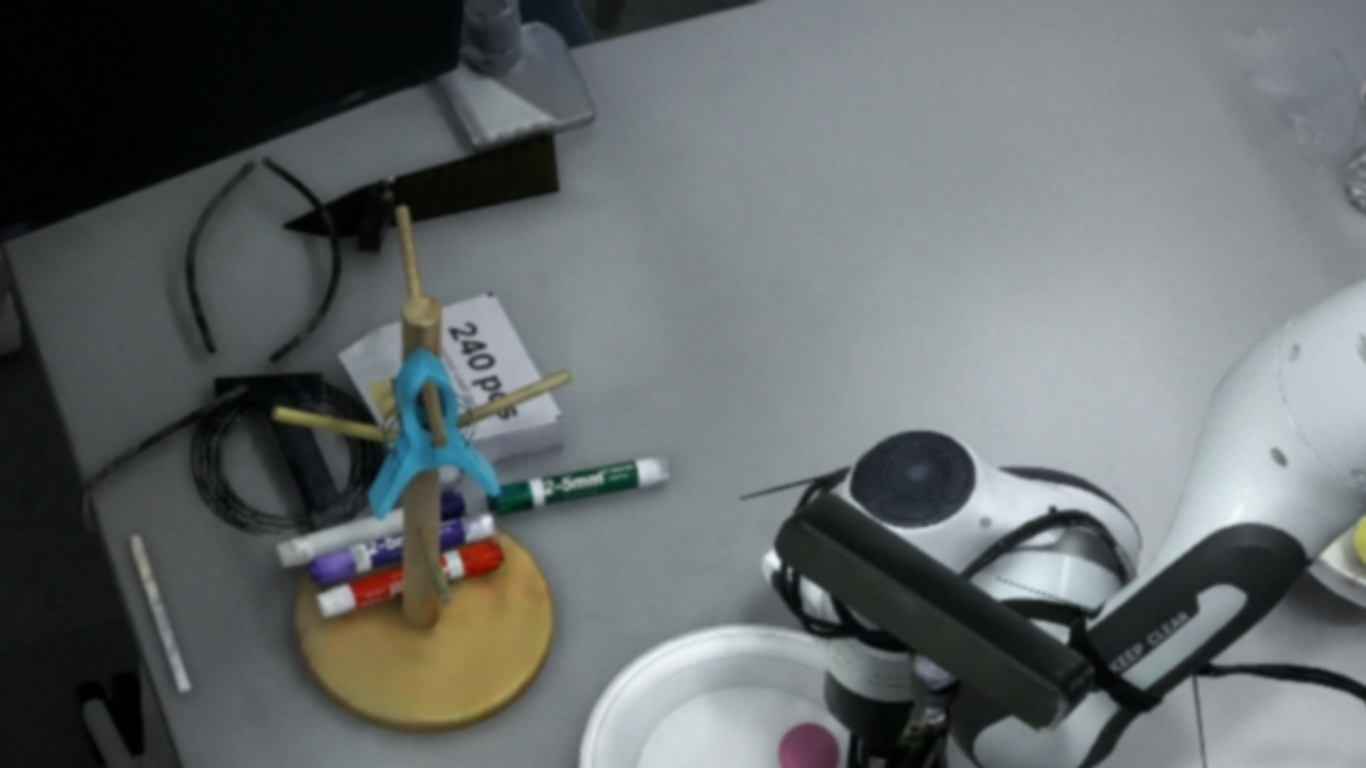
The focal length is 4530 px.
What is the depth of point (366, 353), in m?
3.040
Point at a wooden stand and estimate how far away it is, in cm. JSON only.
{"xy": [449, 636], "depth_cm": 294.2}
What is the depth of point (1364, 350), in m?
2.368
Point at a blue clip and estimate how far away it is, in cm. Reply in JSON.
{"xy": [383, 491], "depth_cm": 274.3}
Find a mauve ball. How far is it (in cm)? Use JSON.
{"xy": [805, 764], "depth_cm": 287.6}
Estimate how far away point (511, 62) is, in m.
3.209
